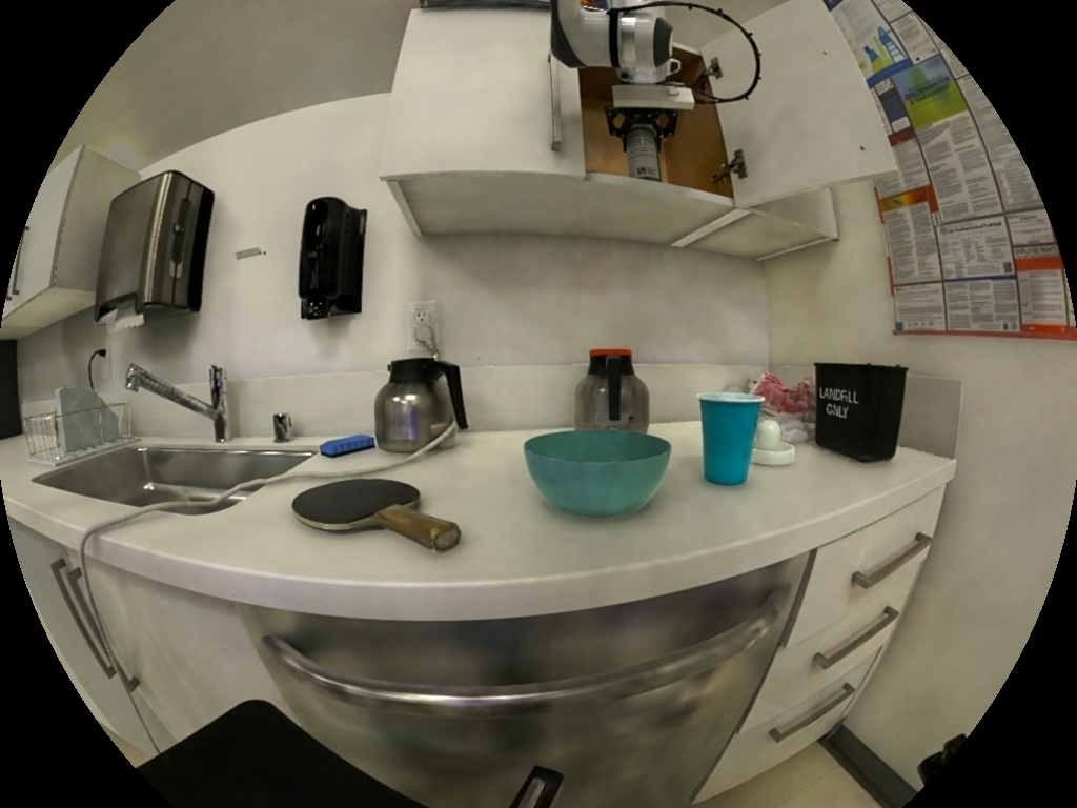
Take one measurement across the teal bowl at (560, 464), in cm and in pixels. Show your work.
Real size ≈ 14.5 cm
Opposite edges: (529, 473), (665, 473)
Apparent size = 665 − 529 = 136 px
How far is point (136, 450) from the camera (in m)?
0.60
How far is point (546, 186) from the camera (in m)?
0.58
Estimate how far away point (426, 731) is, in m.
0.28
